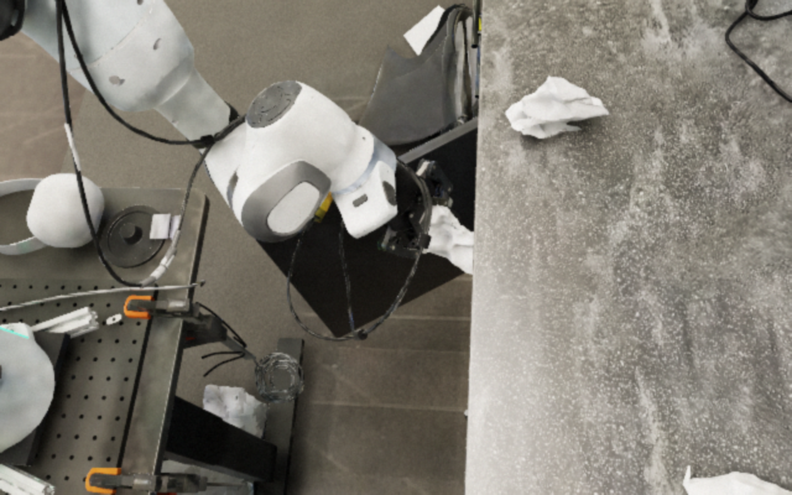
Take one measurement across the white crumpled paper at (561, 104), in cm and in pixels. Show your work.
True size ≈ 10.0 cm
Edge pixels: (516, 129), (586, 91)
Apparent size = sqrt((586 - 516)^2 + (129 - 91)^2) = 80 px
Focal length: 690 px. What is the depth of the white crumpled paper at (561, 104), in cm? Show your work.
Distance from the camera = focal length * true size / apparent size = 690 * 10.0 / 80 = 86.2 cm
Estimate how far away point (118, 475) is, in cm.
82.1
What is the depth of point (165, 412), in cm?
89.0
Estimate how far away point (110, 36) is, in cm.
58.5
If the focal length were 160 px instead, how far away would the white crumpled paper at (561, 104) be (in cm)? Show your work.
Distance from the camera = focal length * true size / apparent size = 160 * 10.0 / 80 = 20.0 cm
